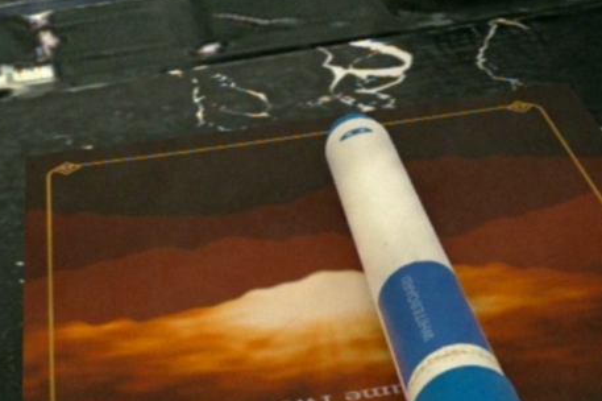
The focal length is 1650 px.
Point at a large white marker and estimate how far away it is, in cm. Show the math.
Position in the image: (406, 284)
Endpoints: (363, 268), (438, 240)
Size in pixels = sqrt((438 - 363)^2 + (268 - 240)^2) = 80 px
Physical size: about 1.6 cm
Distance = focal length * physical size / size in pixels = 1650 * 1.6 / 80 = 33.0 cm
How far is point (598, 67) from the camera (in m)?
0.480
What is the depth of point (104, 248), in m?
0.358
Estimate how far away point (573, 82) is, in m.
0.472
